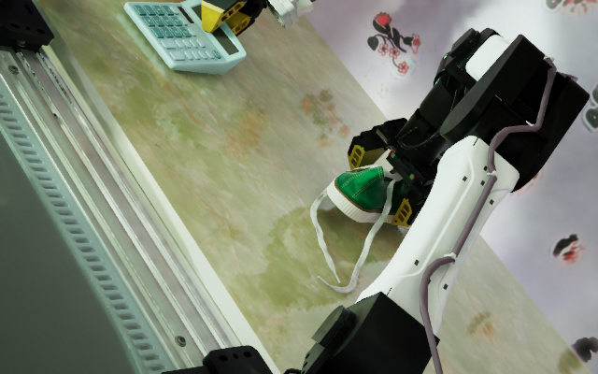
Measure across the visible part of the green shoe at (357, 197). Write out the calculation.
Real size: about 7.1 cm
Edges: (342, 213), (383, 172)
Size in the image = sqrt((383 - 342)^2 + (213 - 172)^2) = 58 px
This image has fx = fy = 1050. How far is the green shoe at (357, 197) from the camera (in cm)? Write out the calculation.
Depth = focal length * real size / size in the image = 1050 * 7.1 / 58 = 128.5 cm
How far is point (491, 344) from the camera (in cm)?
139.6
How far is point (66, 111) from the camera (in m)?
1.102
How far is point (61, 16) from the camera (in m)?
1.244
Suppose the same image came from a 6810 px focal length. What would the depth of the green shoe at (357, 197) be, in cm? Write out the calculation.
Depth = focal length * real size / size in the image = 6810 * 7.1 / 58 = 833.6 cm
